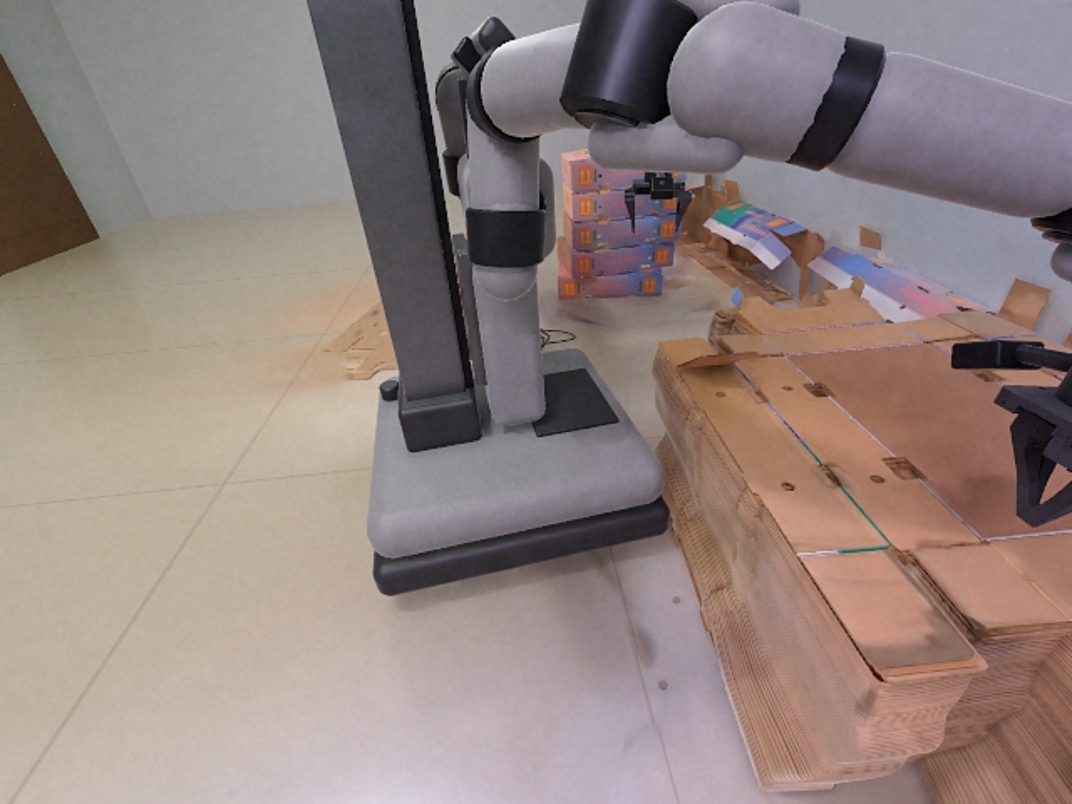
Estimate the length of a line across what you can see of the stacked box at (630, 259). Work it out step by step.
Actual span: about 43.8 cm
Edge pixels: (557, 256), (673, 261)
Span in the image = sqrt((673 - 557)^2 + (261 - 256)^2) = 116 px
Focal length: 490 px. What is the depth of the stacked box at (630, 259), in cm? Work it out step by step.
Depth = focal length * actual span / span in the image = 490 * 43.8 / 116 = 185.0 cm
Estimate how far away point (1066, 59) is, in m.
0.858
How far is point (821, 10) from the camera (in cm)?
145.6
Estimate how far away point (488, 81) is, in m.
0.441
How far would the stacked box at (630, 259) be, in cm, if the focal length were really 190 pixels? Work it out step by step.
Depth = focal length * actual span / span in the image = 190 * 43.8 / 116 = 71.7 cm
